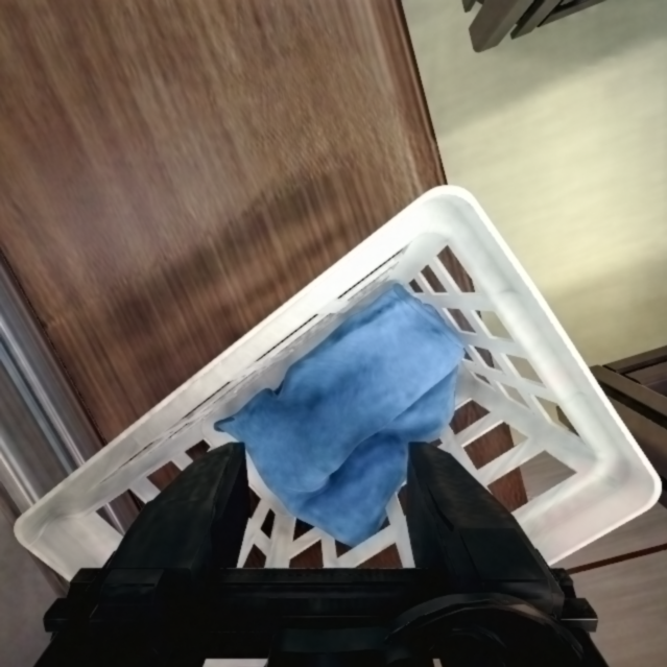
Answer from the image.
what depth is the white plastic basket at (598,493) at
Use inches.
Answer: approximately 4.3 inches
How far off is the blue cloth at (302,447) from whoever took this picture (inches)?
Answer: approximately 5.6 inches
What's the z-distance of the surface at (497,613) from the camera (inches)?
Answer: approximately 2.2 inches
Which one is closer up, the surface at (319,571) or the surface at (436,167)?
Answer: the surface at (319,571)
For this image, is the surface at (97,368) less than 10 inches away from the camera? Reply YES or NO.
Answer: YES
I'm checking: the surface at (491,584) further than 1 inch from the camera? Reply YES or NO.
Answer: YES
From the camera, how far is the surface at (148,486) (inches)?
Answer: approximately 5.2 inches
distance from camera to the surface at (329,201) (inches)?
Answer: approximately 5.6 inches
